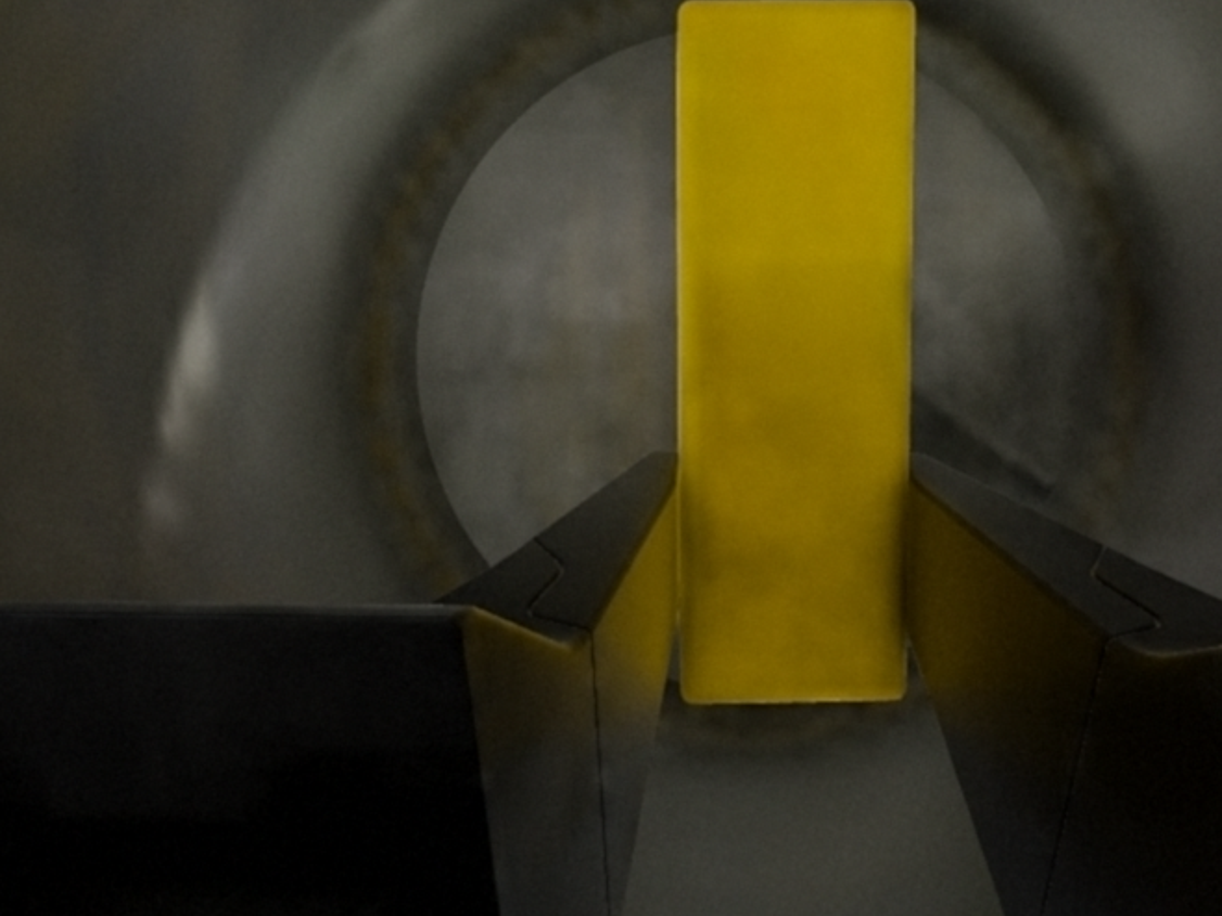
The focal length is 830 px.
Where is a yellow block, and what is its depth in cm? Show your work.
Location: (776, 395)
Edge pixels: (795, 0), (795, 700)
Size in the image = 700 - 0 = 700 px
Real size: about 8.1 cm
Distance = focal length * real size / size in the image = 830 * 8.1 / 700 = 9.6 cm
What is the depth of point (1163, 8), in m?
0.131
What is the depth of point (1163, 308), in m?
0.160
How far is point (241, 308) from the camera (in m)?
0.134
